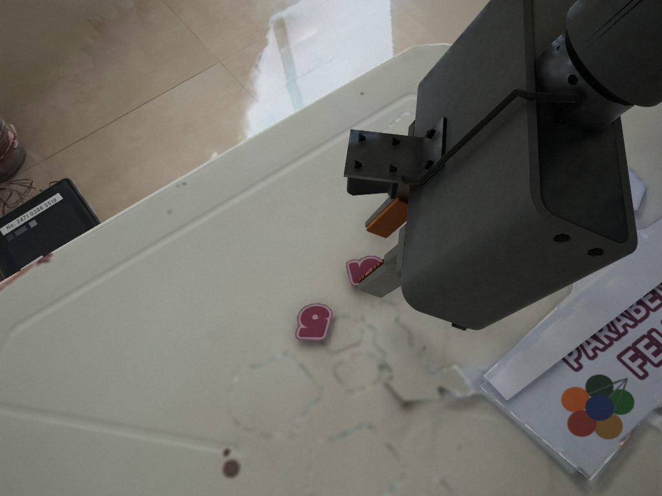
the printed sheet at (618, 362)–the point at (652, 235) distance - 8.6 centimeters
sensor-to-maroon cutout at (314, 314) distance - 37.5 centimeters
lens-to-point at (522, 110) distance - 22.5 centimeters
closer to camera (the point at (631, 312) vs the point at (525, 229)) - the point at (525, 229)
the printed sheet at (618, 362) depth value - 33.8 centimeters
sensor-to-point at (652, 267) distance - 36.3 centimeters
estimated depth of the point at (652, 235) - 37.4 centimeters
